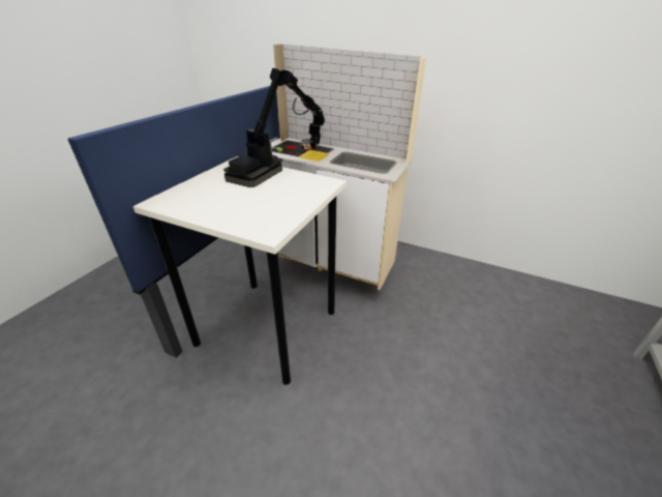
<question>Can you tell how far the point at (330, 38) is from the camera (metres)?</question>
<answer>1.89 m</answer>
<question>How far is the point at (411, 330) located from the point at (338, 89) (metres)?</question>
<answer>1.23 m</answer>
<question>Which sits further from the lens, the point at (626, 80) or the point at (59, 468)?</question>
<answer>the point at (626, 80)</answer>
<question>Compute the depth of the point at (411, 330) in camera coordinates. In metres, please.</question>
<answer>1.71 m</answer>
<question>Depth to the point at (338, 89), please. In metres, please.</question>
<answer>1.61 m</answer>
<question>Where along the depth axis is the point at (540, 427), counting from the camera (metres)?</question>
<answer>1.30 m</answer>
